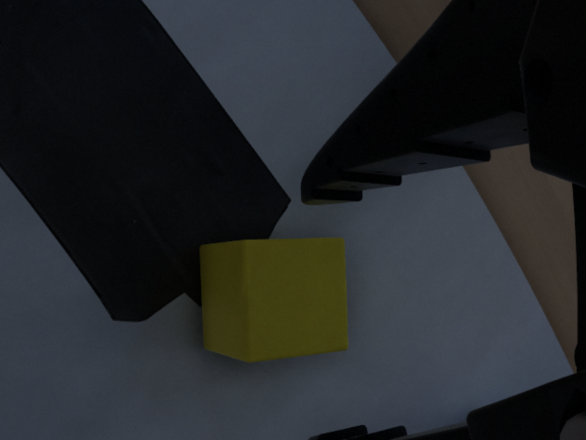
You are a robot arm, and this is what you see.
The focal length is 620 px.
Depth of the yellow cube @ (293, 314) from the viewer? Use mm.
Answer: approx. 126 millimeters
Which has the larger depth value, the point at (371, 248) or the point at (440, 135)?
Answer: the point at (371, 248)
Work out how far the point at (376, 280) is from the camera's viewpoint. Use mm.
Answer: approx. 169 millimeters
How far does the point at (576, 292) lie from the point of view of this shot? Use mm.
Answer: approx. 226 millimeters
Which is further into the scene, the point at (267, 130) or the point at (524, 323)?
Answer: the point at (524, 323)
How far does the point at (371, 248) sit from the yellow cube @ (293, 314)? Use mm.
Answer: approx. 49 millimeters
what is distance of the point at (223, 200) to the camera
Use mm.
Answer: approx. 148 millimeters
